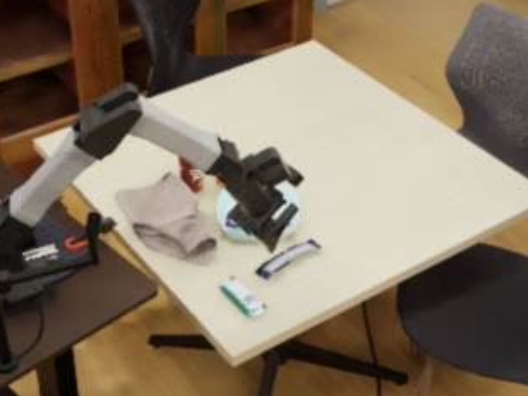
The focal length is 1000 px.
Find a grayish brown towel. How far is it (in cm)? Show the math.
Pixel: (158, 223)
Opposite edges: (141, 241), (197, 207)
Size in pixels = sqrt((197 - 141)^2 + (241 - 207)^2) = 66 px
Actual size: about 14.6 cm
Depth = focal length * actual size / size in pixels = 1000 * 14.6 / 66 = 221.2 cm
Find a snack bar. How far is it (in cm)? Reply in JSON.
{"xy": [264, 273], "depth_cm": 212.0}
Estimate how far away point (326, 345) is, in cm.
291.8
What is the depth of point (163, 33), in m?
3.192
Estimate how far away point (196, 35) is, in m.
3.586
